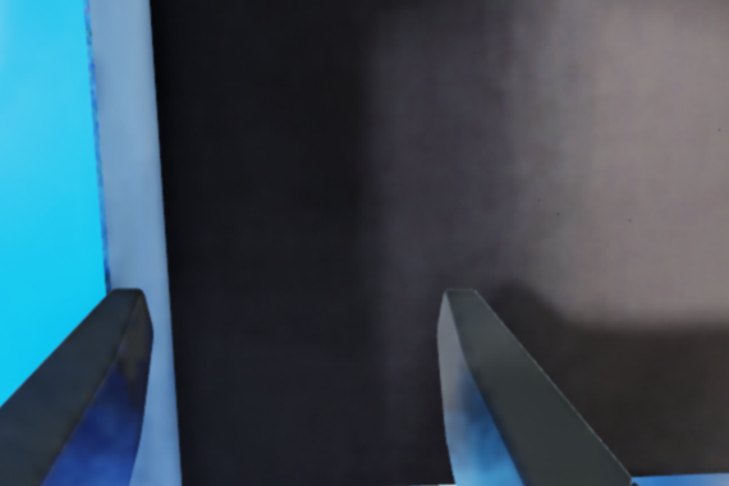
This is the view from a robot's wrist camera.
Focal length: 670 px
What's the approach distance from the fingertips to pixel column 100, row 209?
roughly 0.6 cm

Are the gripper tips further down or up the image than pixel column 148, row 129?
down

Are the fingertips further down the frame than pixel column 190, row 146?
yes

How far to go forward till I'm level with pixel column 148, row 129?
roughly 4.0 cm

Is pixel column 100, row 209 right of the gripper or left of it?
left

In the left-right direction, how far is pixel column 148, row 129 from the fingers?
2.8 cm left

